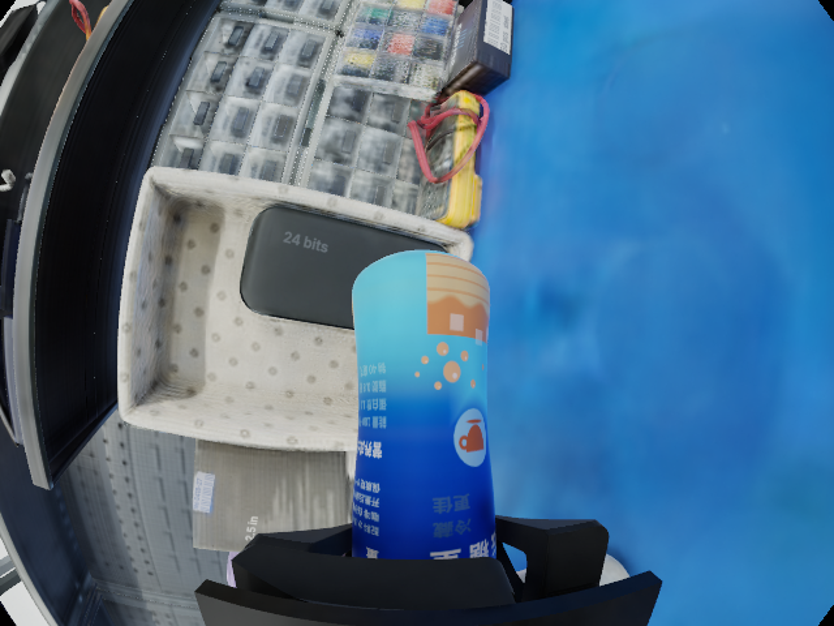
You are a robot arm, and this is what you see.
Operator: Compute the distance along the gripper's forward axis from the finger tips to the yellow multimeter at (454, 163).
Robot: Approx. 17.6cm.
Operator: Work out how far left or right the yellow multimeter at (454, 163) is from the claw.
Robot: 3.7cm right.
